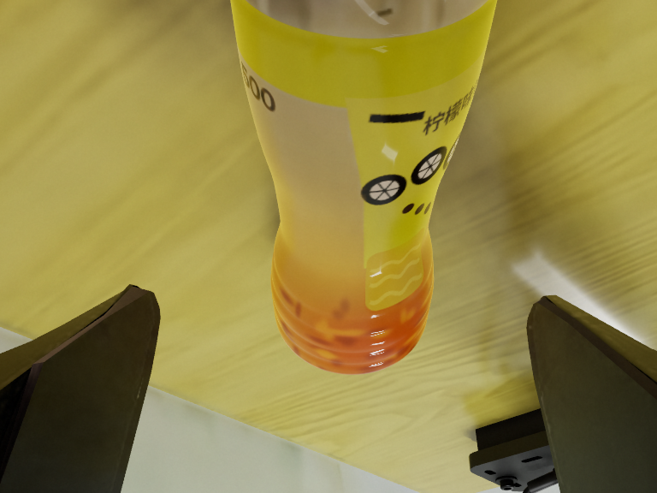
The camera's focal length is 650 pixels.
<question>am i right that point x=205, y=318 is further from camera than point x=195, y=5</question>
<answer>yes</answer>
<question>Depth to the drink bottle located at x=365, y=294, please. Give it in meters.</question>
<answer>0.228</answer>
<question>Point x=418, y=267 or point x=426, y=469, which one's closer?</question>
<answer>point x=418, y=267</answer>
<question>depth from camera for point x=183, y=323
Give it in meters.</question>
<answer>0.364</answer>
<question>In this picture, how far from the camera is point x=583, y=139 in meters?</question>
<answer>0.251</answer>
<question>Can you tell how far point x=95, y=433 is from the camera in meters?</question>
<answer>0.118</answer>
